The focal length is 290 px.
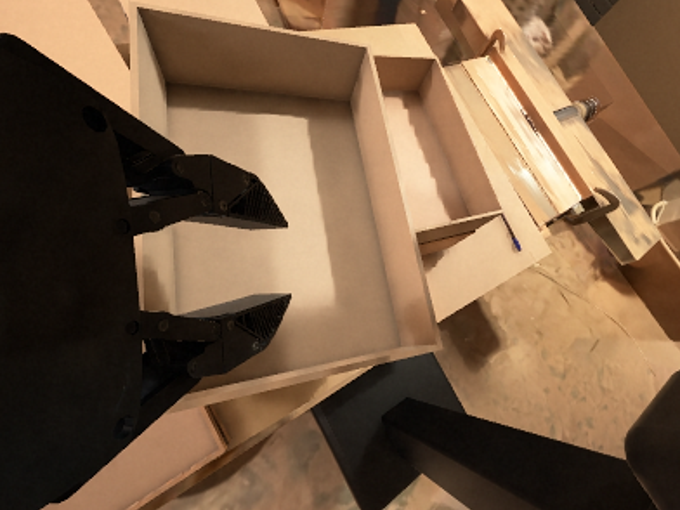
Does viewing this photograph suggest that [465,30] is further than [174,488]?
Yes

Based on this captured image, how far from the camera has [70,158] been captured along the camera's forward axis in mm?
66

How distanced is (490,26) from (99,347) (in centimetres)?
146.5

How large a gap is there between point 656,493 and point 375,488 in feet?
3.39

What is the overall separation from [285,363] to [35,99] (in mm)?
274

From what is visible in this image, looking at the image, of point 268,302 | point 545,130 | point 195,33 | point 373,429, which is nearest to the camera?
point 268,302

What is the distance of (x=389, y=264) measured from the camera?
0.34m

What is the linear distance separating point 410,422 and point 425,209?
0.74 metres

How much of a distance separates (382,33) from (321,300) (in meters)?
0.88

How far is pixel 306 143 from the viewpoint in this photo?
1.276 feet

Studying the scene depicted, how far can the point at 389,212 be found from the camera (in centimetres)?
33.0

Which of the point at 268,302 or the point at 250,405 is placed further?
the point at 250,405

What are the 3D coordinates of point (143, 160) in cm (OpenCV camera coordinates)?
(-6.4, -3.1, 11.0)

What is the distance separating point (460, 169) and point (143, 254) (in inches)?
22.33

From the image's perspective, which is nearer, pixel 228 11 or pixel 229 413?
pixel 229 413

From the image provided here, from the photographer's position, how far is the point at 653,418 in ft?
0.83

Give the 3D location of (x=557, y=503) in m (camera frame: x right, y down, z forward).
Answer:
(0.344, 0.391, 0.395)

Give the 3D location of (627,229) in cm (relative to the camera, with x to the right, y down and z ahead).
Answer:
(101.5, -8.6, 91.6)

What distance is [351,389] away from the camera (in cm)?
112.1

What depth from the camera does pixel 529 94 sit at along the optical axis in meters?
0.92

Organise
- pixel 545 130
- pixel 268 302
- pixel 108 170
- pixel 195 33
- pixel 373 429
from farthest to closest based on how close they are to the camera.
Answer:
1. pixel 373 429
2. pixel 545 130
3. pixel 195 33
4. pixel 268 302
5. pixel 108 170

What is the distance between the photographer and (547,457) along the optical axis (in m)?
0.48

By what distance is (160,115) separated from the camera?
33.3 cm
